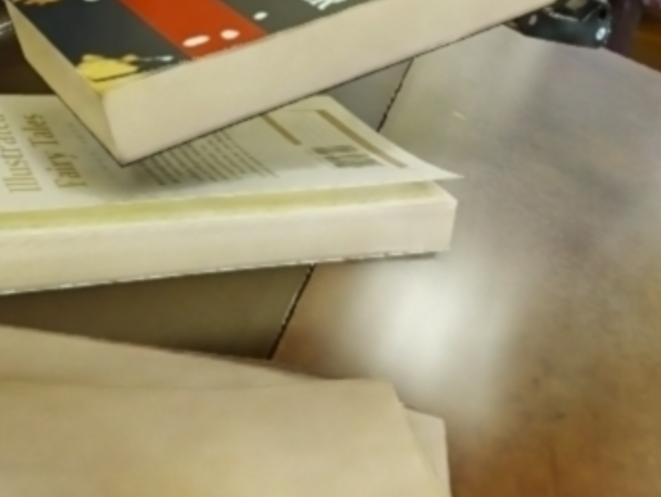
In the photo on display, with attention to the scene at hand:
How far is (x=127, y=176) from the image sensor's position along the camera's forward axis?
0.347 m

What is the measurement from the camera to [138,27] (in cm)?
31.5

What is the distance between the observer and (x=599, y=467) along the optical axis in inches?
11.93

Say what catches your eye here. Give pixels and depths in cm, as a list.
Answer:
- book [235,34]: 30.2 cm

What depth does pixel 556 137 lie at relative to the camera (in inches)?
24.54

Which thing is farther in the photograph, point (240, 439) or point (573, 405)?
point (573, 405)

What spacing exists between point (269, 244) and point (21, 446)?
13.6cm

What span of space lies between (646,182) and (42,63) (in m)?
0.419

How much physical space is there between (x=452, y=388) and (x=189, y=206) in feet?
0.395

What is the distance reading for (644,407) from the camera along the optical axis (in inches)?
13.68

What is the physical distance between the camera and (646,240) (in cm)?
50.8

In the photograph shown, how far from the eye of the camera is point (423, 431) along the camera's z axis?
0.938 ft

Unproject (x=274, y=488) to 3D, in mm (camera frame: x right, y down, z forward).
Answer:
(-14, 64, 231)

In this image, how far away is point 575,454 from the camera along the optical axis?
305 mm

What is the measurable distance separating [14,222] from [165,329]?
0.201 ft

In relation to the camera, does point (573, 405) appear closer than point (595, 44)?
Yes

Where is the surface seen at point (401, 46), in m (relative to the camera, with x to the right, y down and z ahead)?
(0.027, -0.075, 0.333)

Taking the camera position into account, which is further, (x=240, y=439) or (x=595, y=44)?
(x=595, y=44)
